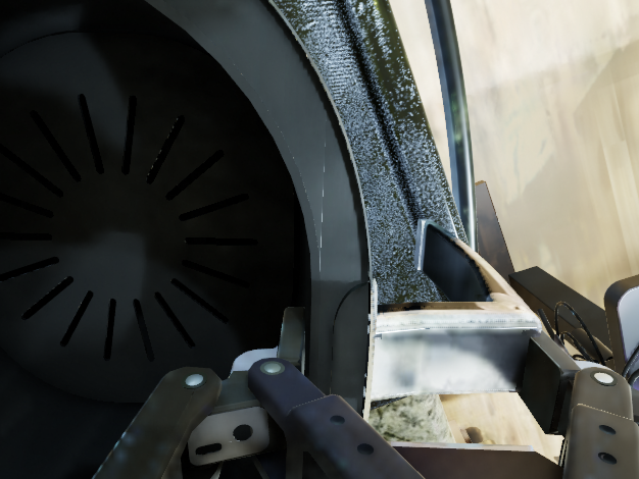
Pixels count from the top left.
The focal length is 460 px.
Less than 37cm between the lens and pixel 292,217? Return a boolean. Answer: true
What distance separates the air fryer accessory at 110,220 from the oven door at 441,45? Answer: ~25.8cm
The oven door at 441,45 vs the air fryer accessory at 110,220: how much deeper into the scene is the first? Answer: ~9.1cm
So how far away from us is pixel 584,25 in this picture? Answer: ~116.5cm
